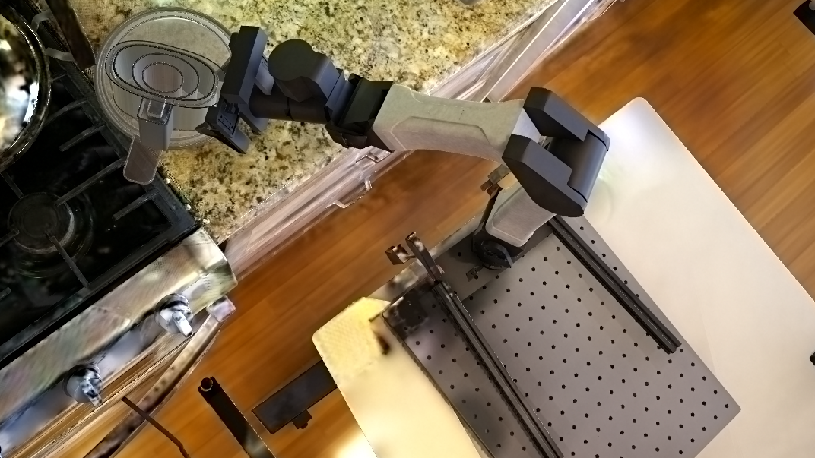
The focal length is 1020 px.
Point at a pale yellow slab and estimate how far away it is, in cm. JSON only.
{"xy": [400, 393], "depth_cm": 139.7}
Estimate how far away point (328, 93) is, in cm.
118.4
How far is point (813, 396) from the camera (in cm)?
152.9
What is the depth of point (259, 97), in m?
1.25
